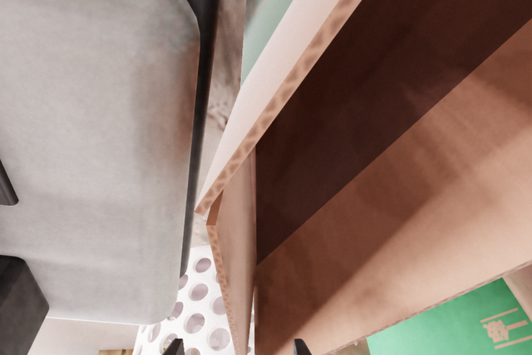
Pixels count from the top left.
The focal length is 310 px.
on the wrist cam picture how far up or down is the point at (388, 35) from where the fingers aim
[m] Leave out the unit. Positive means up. 0.108
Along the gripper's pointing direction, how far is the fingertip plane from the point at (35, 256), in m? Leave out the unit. 0.190
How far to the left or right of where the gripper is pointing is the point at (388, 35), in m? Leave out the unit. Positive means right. 0.094
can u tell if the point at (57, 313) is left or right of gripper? left
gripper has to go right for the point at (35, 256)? no
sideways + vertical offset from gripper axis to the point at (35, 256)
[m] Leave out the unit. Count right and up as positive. [-0.227, -0.106]
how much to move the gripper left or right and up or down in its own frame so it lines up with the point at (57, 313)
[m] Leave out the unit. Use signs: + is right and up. [-0.266, -0.240]
